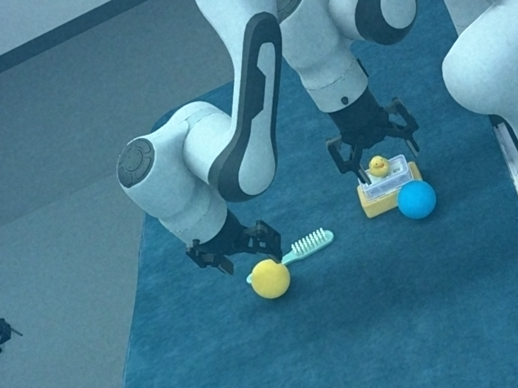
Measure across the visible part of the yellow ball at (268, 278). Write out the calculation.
Physical span ≈ 6.4 cm
Edges: (251, 273), (288, 285)
Span in the image = √((288 − 251)² + (285 − 273)²) = 39 px
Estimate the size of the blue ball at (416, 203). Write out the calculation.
Physical span ≈ 6.3 cm
Edges: (416, 180), (416, 218)
Span in the image = 218 − 180 = 38 px
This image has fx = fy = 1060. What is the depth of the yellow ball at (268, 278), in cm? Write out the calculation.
Distance from the camera = focal length × physical span ÷ span in the image = 1060 × 6.4 ÷ 39 = 173.9 cm
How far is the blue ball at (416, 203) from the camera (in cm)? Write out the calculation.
Distance from the camera = focal length × physical span ÷ span in the image = 1060 × 6.3 ÷ 38 = 175.7 cm
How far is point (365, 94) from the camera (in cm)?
162.6
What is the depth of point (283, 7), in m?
1.535
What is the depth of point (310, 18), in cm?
152.8
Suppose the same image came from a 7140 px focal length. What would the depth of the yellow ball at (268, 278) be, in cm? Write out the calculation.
Distance from the camera = focal length × physical span ÷ span in the image = 7140 × 6.4 ÷ 39 = 1171.7 cm
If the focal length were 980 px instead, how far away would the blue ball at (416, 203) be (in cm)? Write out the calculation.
Distance from the camera = focal length × physical span ÷ span in the image = 980 × 6.3 ÷ 38 = 162.5 cm
